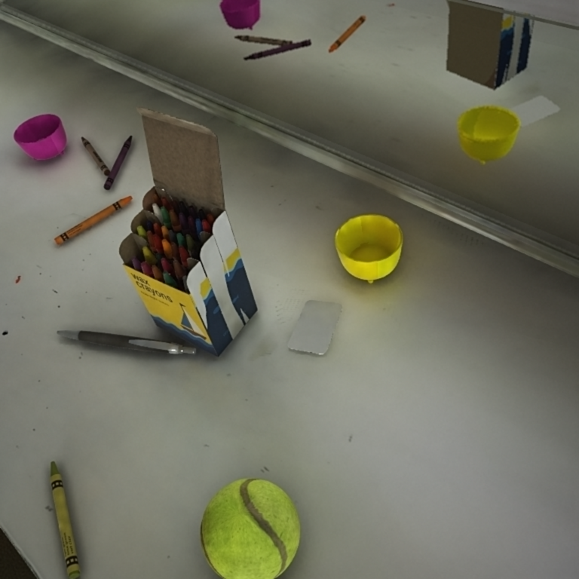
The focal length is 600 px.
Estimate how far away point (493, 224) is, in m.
0.539
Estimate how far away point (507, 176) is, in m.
0.495
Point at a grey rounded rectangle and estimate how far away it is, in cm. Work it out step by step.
Position in the image: (317, 329)
Opposite edges: (297, 319), (333, 332)
Size in the image = sqrt((333 - 297)^2 + (332 - 319)^2) = 38 px
Physical size ≈ 3.4 cm
Distance from the camera = focal length * physical size / size in the image = 600 * 3.4 / 38 = 53.7 cm
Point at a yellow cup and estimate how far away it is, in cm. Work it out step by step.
Position in the image: (359, 237)
Opposite edges: (340, 261), (401, 230)
Size in the image = sqrt((401 - 340)^2 + (261 - 230)^2) = 68 px
Physical size ≈ 5.8 cm
Distance from the camera = focal length * physical size / size in the image = 600 * 5.8 / 68 = 51.2 cm
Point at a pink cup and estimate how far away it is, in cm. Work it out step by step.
Position in the image: (49, 126)
Opposite edges: (18, 144), (64, 131)
Size in the image = sqrt((64 - 18)^2 + (144 - 131)^2) = 48 px
Physical size ≈ 5.5 cm
Distance from the camera = focal length * physical size / size in the image = 600 * 5.5 / 48 = 68.8 cm
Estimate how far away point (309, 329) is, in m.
0.509
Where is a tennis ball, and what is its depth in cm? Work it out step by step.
Position in the image: (251, 524)
Opposite edges: (200, 528), (299, 528)
Size in the image = 299 - 200 = 99 px
Physical size ≈ 6.1 cm
Distance from the camera = focal length * physical size / size in the image = 600 * 6.1 / 99 = 37.0 cm
